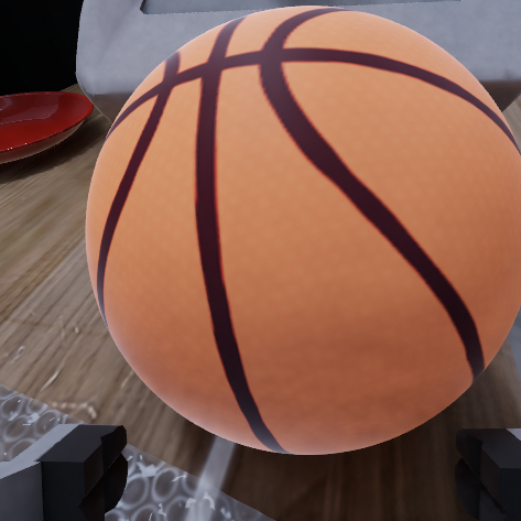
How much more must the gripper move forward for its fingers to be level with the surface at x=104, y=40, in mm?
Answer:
75mm or so.
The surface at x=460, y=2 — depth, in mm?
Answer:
It's about 150mm away.
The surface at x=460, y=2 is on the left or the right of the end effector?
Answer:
Right, as far as I can tell.
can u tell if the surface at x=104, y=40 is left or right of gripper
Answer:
Left.
